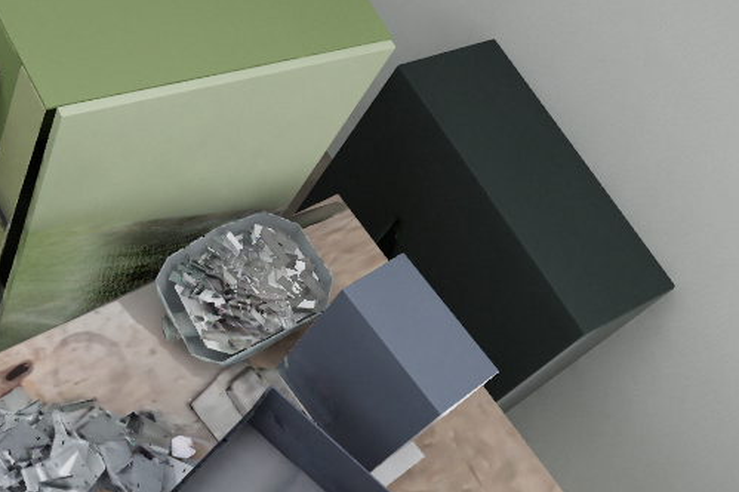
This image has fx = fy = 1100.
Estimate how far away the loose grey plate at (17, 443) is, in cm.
173.7
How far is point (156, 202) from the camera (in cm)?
181.2
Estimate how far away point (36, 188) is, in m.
1.594
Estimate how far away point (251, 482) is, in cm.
180.3
